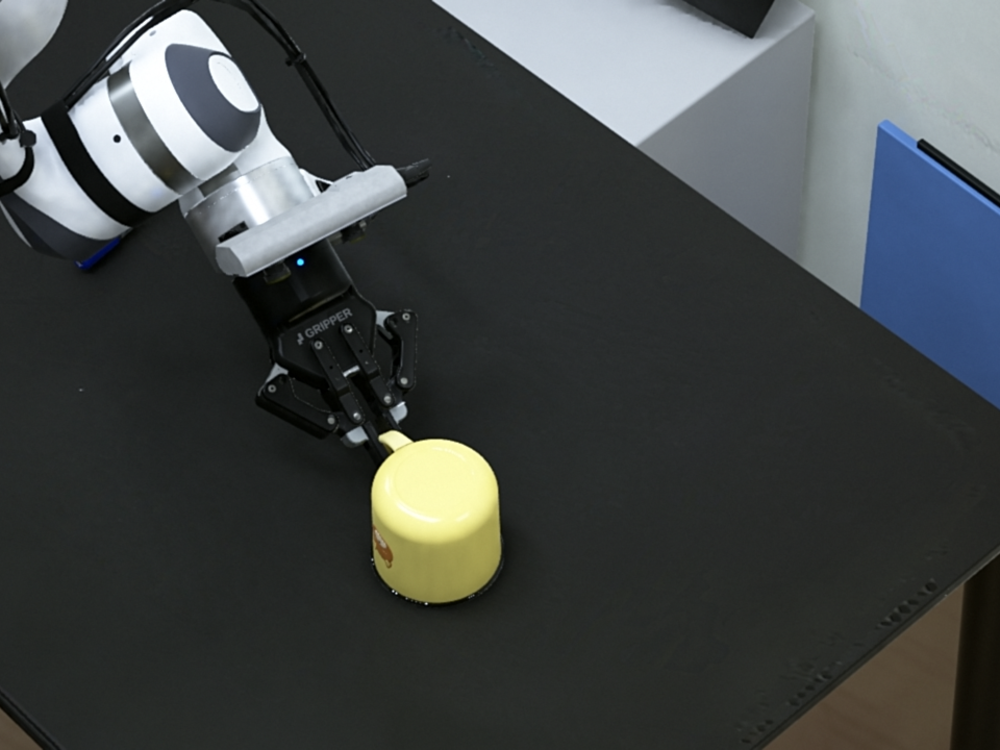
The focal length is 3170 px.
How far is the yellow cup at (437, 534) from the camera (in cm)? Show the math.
True size: about 11.8 cm
Edge pixels: (435, 607), (440, 439)
Size in the image = sqrt((440 - 435)^2 + (607 - 439)^2) = 168 px
Depth = focal length * true size / size in the image = 3170 * 11.8 / 168 = 222.7 cm
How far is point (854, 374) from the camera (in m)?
2.366
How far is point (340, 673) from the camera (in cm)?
218.7
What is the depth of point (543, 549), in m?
2.258
